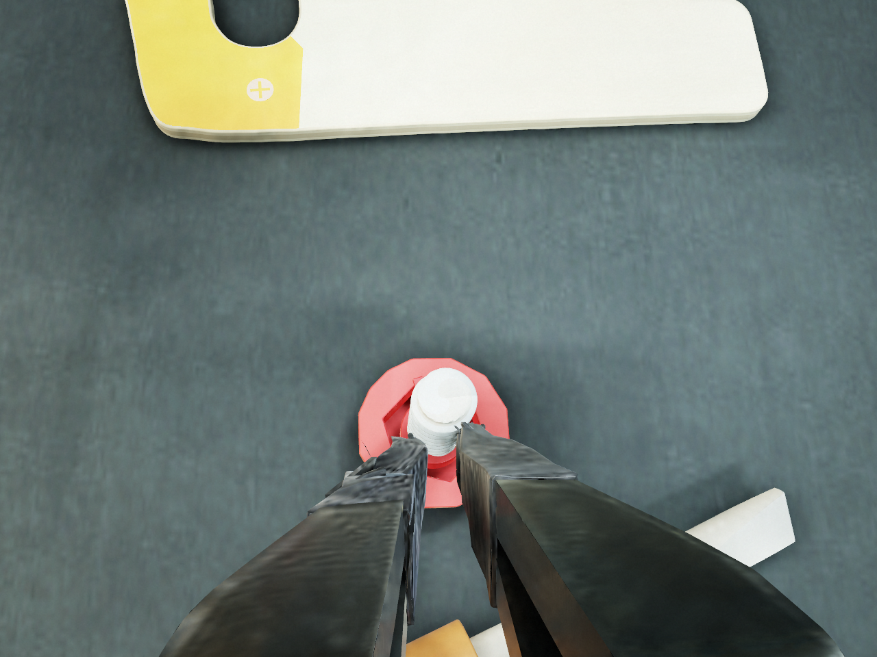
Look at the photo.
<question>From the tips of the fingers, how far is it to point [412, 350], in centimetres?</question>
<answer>5.6 centimetres</answer>
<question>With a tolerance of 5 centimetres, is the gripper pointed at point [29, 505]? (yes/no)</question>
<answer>No</answer>
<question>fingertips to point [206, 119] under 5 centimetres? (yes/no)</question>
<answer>No</answer>
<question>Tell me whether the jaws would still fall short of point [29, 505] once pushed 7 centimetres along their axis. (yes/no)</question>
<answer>No</answer>
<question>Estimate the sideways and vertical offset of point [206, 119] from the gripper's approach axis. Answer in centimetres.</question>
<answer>5.1 centimetres to the left, 3.7 centimetres up</answer>
